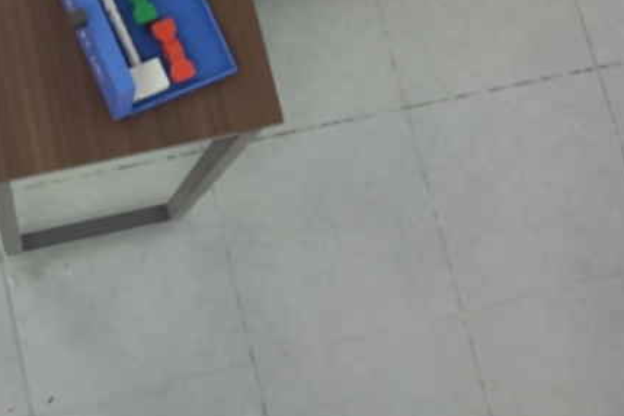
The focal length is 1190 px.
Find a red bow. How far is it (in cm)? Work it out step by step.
Location: (182, 64)
Edge pixels: (160, 21), (186, 79)
Apparent size = sqrt((186 - 160)^2 + (79 - 21)^2) = 64 px
True size: about 6.9 cm
Depth = focal length * true size / apparent size = 1190 * 6.9 / 64 = 128.3 cm
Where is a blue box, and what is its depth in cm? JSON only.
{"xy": [192, 26], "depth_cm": 130.7}
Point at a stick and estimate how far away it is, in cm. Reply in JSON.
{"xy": [146, 74], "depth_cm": 127.0}
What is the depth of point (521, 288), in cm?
220.5
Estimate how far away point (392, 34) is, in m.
2.30
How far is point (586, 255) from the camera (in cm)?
223.4
